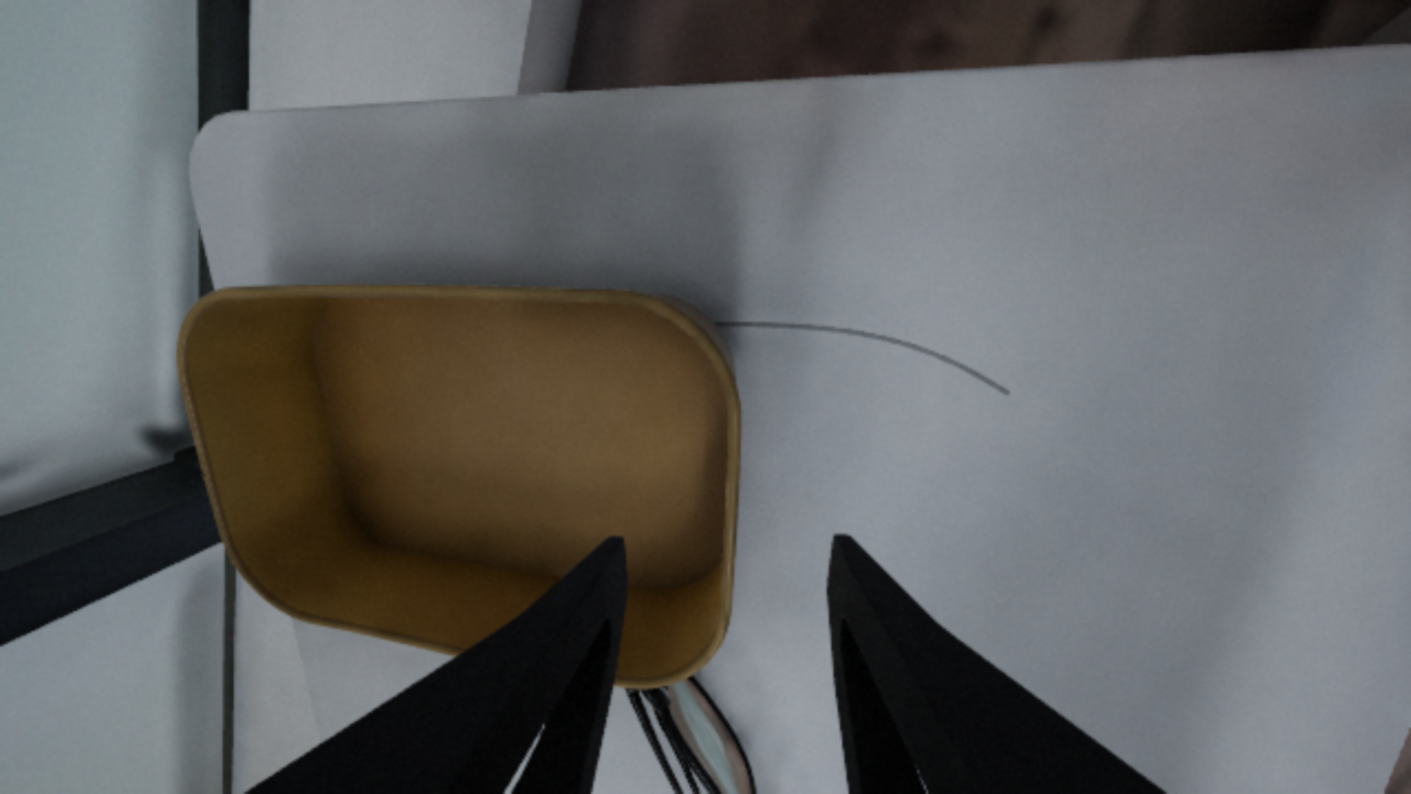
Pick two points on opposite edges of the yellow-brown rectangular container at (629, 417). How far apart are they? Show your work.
Physical span ≈ 17.1 cm
Edge pixels: (202, 476), (738, 491)
Span in the image = √((738 - 202)² + (491 - 476)²) = 536 px
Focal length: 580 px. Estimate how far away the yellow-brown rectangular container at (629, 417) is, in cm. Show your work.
Distance = focal length · physical span / span in the image = 580 · 17.1 / 536 = 18.5 cm
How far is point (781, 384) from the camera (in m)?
0.18
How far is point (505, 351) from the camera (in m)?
0.19
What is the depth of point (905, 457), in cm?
17.5
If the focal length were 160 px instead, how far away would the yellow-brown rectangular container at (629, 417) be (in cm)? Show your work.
Distance = focal length · physical span / span in the image = 160 · 17.1 / 536 = 5.1 cm
